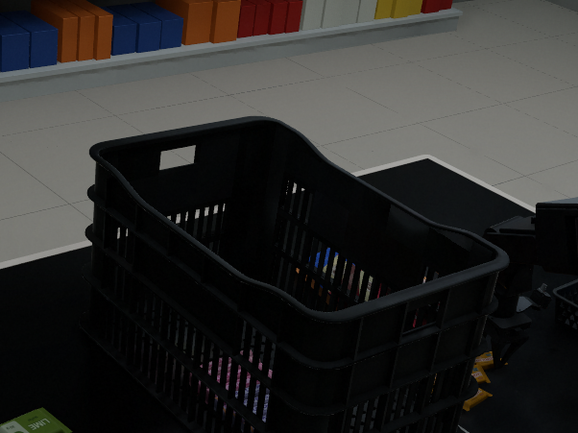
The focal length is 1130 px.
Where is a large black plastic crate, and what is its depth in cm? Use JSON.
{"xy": [380, 338], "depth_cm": 146.1}
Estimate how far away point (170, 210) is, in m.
1.889
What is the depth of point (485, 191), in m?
2.577
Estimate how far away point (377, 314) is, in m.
1.432
